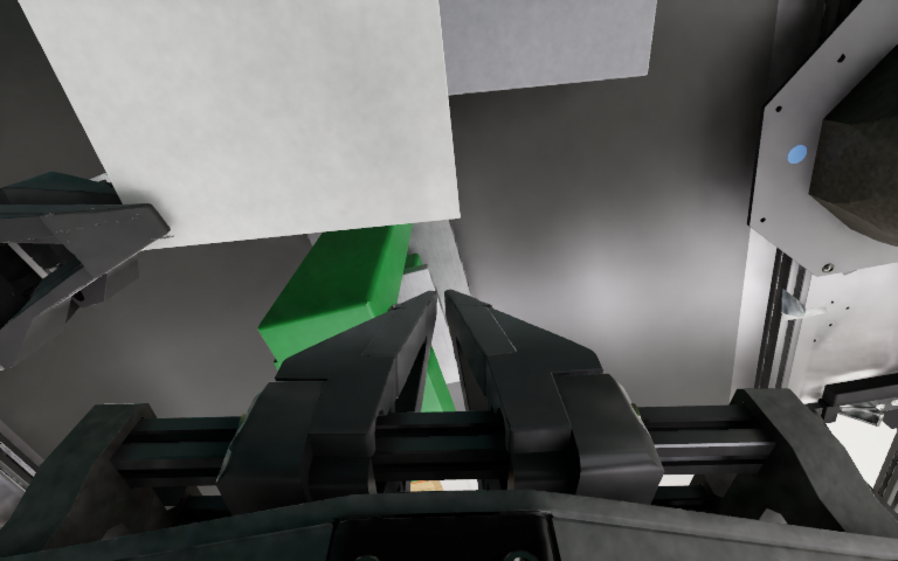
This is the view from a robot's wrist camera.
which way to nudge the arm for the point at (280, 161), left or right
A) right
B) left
B)
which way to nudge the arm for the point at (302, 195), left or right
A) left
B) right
A)
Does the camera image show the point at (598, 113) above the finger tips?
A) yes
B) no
A)
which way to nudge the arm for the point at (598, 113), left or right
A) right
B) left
A)
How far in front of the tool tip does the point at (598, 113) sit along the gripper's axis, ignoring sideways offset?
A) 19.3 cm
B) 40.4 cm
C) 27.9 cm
A)
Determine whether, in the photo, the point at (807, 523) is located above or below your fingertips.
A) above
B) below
B)
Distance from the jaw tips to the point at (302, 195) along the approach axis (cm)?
1.6 cm
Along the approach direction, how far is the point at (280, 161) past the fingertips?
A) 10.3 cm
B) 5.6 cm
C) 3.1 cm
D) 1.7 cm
D)
